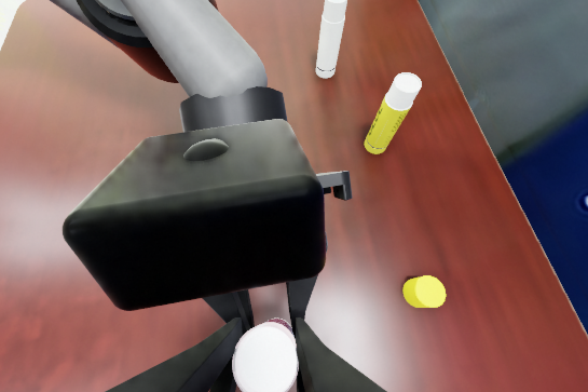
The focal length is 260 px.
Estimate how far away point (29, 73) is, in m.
0.34
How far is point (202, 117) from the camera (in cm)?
11.8
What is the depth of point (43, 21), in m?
0.38
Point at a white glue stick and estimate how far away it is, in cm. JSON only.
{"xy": [336, 3], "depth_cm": 25.2}
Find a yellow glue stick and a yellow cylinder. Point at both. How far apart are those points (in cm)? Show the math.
Yellow glue stick: at (398, 103), depth ≈ 22.0 cm
Yellow cylinder: at (420, 296), depth ≈ 21.0 cm
Offset across the image ≈ 16.2 cm
Depth offset = 22.0 - 21.0 = 1.0 cm
Total distance = sqrt(offset across the image^2 + depth offset^2) = sqrt(16.2^2 + 1.0^2) = 16.2 cm
